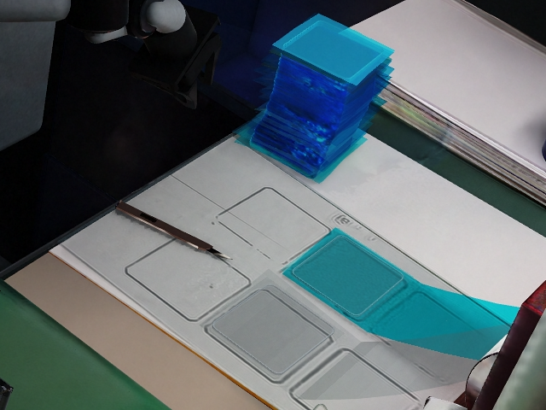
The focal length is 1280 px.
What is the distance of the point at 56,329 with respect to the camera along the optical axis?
115.2 cm

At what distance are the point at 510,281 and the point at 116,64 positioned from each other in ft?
2.644

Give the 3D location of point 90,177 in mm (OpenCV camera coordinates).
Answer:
(-330, -50, 2297)

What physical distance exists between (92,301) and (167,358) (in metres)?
0.117

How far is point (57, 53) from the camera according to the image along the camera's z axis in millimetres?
3215

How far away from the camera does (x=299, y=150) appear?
1755 mm

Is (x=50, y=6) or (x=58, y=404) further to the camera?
(x=50, y=6)

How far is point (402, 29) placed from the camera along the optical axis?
207.0 cm

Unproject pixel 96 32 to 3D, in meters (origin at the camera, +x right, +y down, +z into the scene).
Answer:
(-0.174, -0.171, 1.260)

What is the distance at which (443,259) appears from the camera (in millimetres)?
1692

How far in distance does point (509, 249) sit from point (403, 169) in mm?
198

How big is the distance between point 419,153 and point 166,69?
0.591 metres

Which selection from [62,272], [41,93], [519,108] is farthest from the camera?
[519,108]

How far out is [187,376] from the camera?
1.426 meters

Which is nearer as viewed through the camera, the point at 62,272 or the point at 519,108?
the point at 62,272

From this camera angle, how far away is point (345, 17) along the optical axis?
2.573 metres

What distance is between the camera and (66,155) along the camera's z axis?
2.311m
